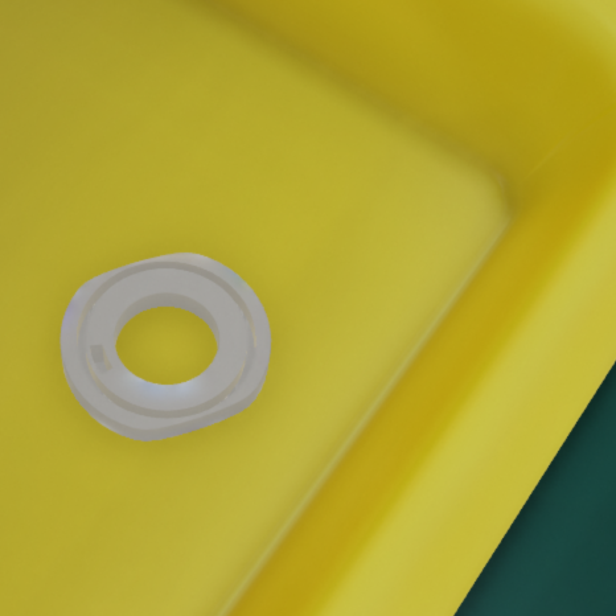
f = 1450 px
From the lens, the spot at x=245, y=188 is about 8.1 in away.
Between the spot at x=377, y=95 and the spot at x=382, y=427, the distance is 2.3 in.
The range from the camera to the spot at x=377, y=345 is 7.7 in.
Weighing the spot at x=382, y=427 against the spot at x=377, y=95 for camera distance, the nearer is the spot at x=382, y=427.
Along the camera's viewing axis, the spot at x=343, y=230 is 8.1 in out.
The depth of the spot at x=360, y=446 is 7.2 in.
